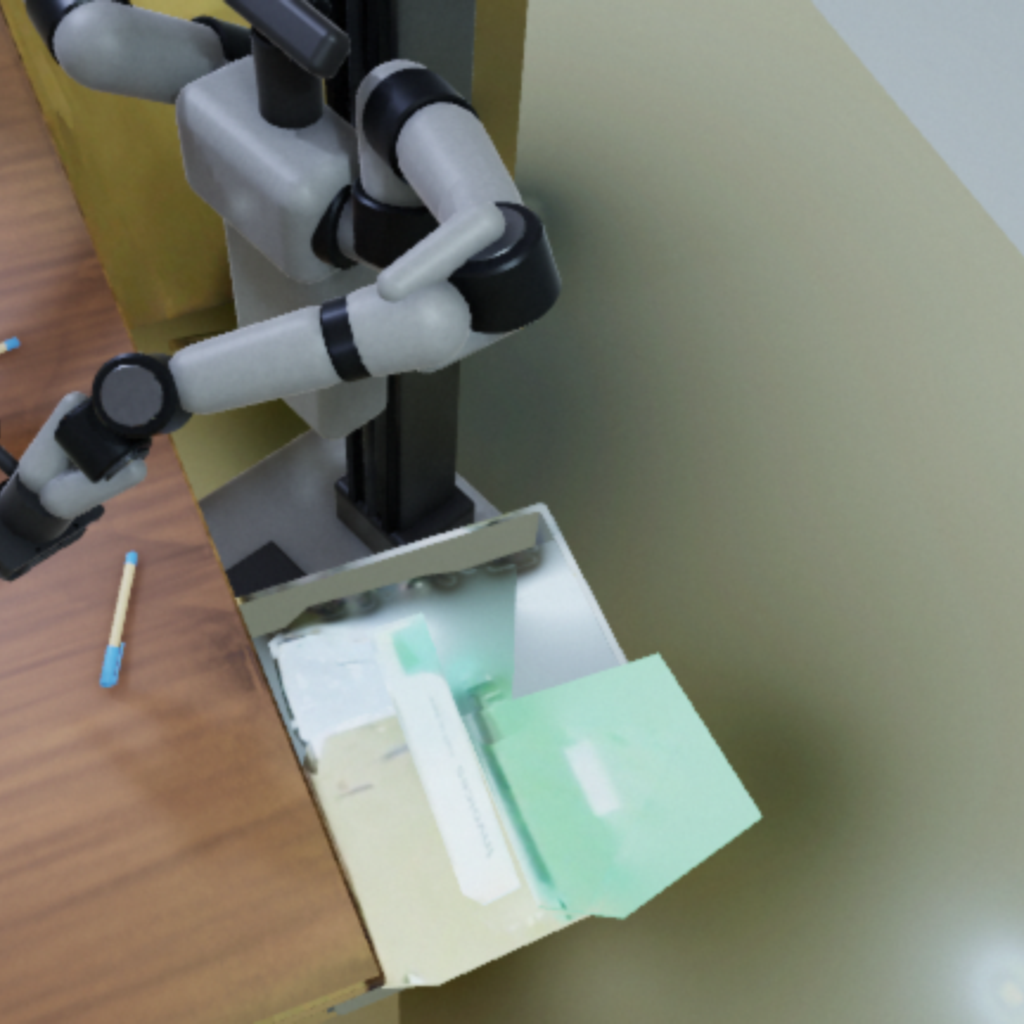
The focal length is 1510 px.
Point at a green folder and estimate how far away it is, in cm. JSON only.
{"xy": [617, 835], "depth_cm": 135.1}
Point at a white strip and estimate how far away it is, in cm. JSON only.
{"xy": [406, 655], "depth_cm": 140.9}
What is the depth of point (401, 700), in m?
1.384
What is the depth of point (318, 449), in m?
2.199
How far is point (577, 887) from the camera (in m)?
1.315
